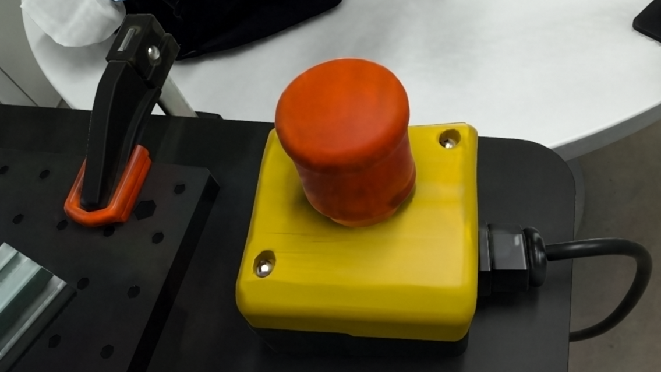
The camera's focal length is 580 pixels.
Next: overall length of the red emergency stop button at (362, 101). I need it in millimetres. Answer in JSON.
Answer:
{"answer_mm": 48}
Estimate the red emergency stop button at (362, 101)'s real width, not how big it looks in the image. I need it in millimetres. Answer in JSON.
Answer:
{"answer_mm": 34}
Please tell me the depth of the red emergency stop button at (362, 101) as seen from the camera. I need it in millimetres. Answer in JSON.
Answer:
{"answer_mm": 154}
